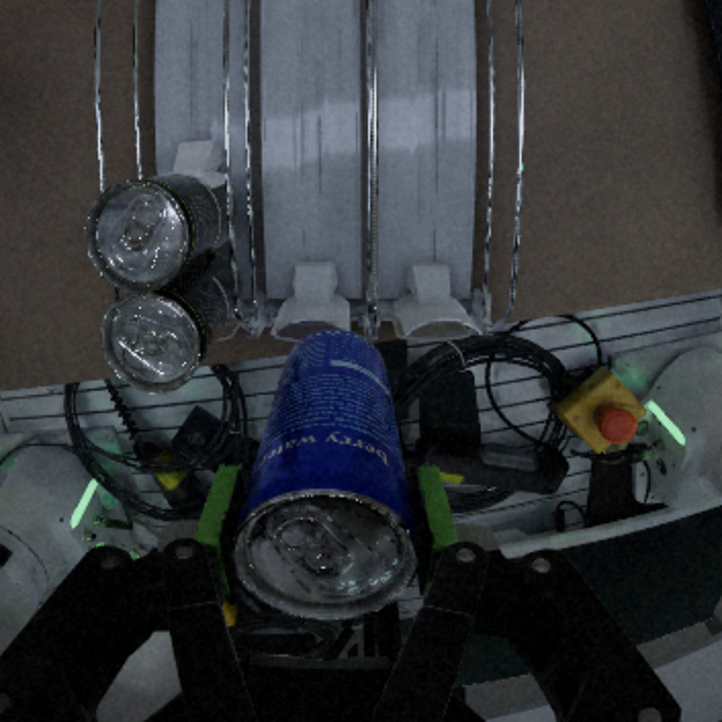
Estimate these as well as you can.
How far does the blue water can @ [342, 516] lie from the point of view of this shot? Round it.
13 cm

Is the spot at pixel [363, 545] located more distant from the camera compared to the spot at pixel [289, 93]?
no

The spot at pixel [311, 95] or the spot at pixel [633, 215]: which one is farther away from the camera?
the spot at pixel [633, 215]

I want the one farther from the camera, the spot at pixel [463, 117] or the spot at pixel [252, 387].
the spot at pixel [252, 387]

If I'm looking through this camera, how far away is the spot at pixel [199, 146]? Round it.
28 cm

Find the distance between the blue water can @ [342, 516] and the spot at pixel [289, 93]. Round it.
26 cm

